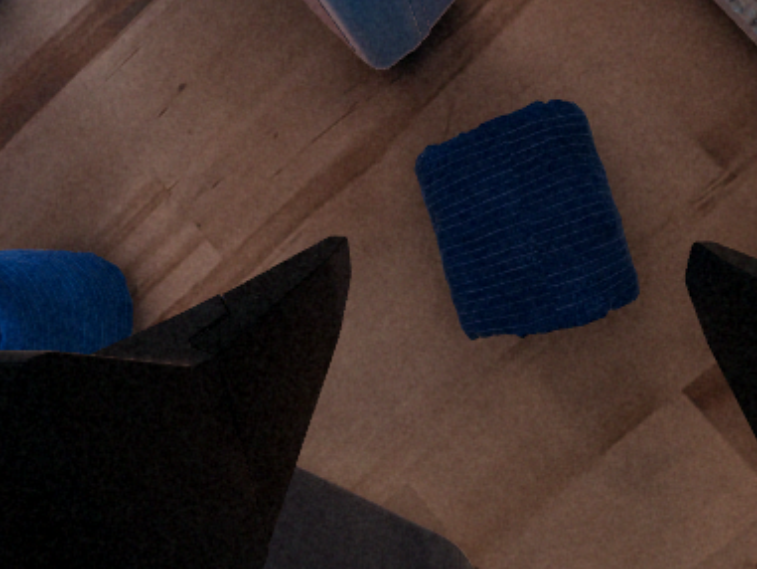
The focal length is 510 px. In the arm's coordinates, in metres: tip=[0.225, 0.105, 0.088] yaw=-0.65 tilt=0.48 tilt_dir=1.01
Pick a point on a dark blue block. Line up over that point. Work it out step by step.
Dark blue block: at (523, 213)
Spot straight below the gripper: (510, 261)
Error right in the picture ≈ 0.003 m
Error up in the picture ≈ 0.011 m
Picture right, in the arm's axes = (cos(yaw), sin(yaw)) = (cos(-0.65), sin(-0.65)) = (0.796, -0.605)
Picture up, in the arm's axes = (-sin(yaw), cos(yaw)) = (0.605, 0.796)
Move = error right · picture right + error up · picture up = 0.003 · (0.796, -0.605) + 0.011 · (0.605, 0.796) = (0.009, 0.007) m
Target = tip + move = (0.225, 0.105) + (0.009, 0.007) = (0.234, 0.112) m
Length of the move = √(0.009² + 0.007²) = 0.011 m
Lined up already (within 0.02 m)? 0.011 < 0.02, so yes
